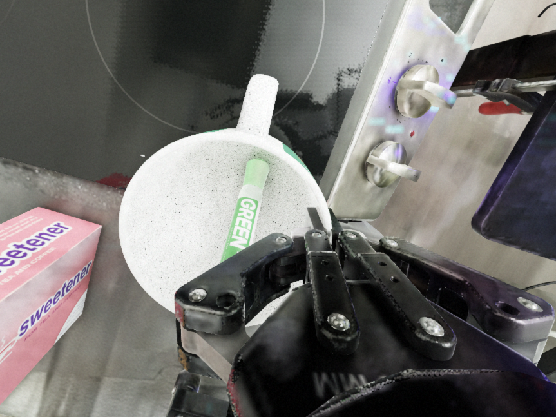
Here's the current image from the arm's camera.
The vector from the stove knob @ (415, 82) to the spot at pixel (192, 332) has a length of 25.0 cm.
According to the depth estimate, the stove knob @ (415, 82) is 21.1 cm from the camera.
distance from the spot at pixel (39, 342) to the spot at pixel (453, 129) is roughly 148.5 cm
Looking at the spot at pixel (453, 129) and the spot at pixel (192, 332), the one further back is the spot at pixel (453, 129).
